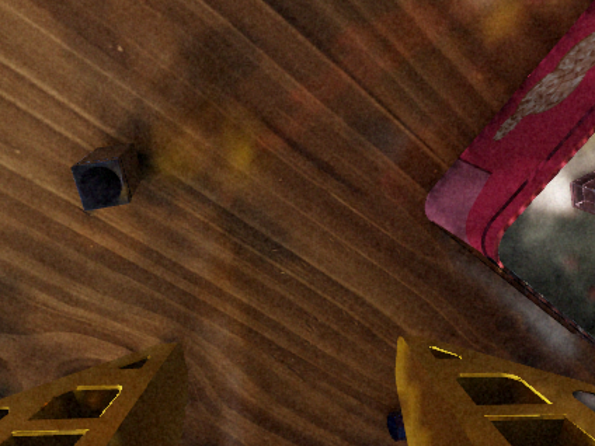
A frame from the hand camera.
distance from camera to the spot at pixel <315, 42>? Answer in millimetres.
179 millimetres

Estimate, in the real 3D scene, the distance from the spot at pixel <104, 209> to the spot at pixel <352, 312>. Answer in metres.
0.150 metres

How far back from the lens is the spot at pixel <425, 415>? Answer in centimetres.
7.2 centimetres

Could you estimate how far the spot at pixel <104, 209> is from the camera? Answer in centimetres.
18.5 centimetres

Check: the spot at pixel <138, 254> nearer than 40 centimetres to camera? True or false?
true

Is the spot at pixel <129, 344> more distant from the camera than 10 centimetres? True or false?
true

